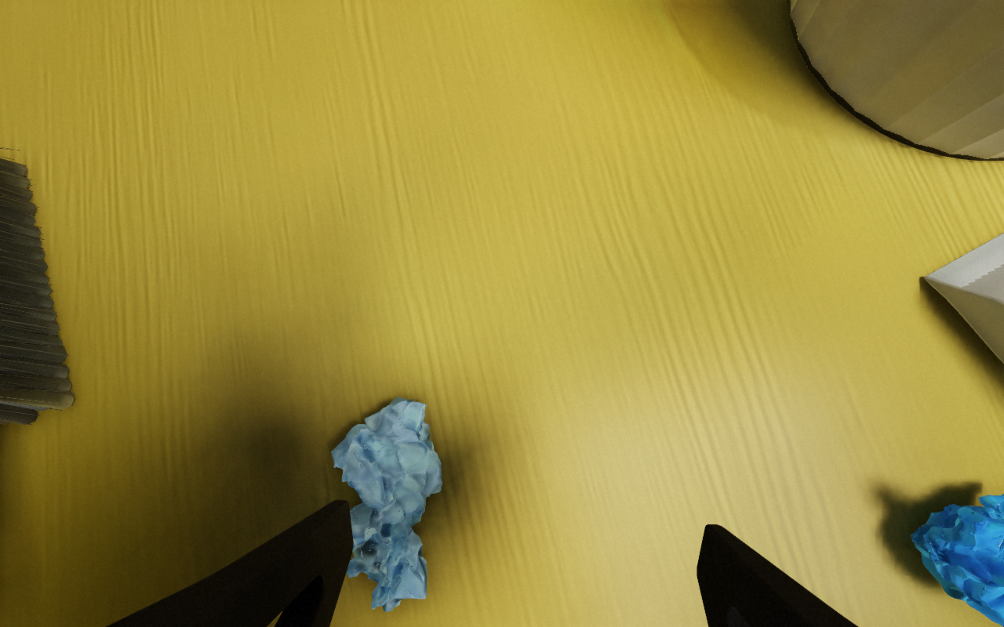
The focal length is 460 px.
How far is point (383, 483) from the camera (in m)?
0.18
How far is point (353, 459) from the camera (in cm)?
18.4
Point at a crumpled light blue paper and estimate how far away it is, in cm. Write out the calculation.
Position in the image: (387, 466)
Edges: (380, 411), (403, 598)
Span in the image = sqrt((403 - 380)^2 + (598 - 411)^2) = 188 px
True span ≈ 7.5 cm
Distance from the camera = focal length * true span / span in the image = 460 * 7.5 / 188 = 18.4 cm
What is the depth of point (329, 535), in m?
0.09
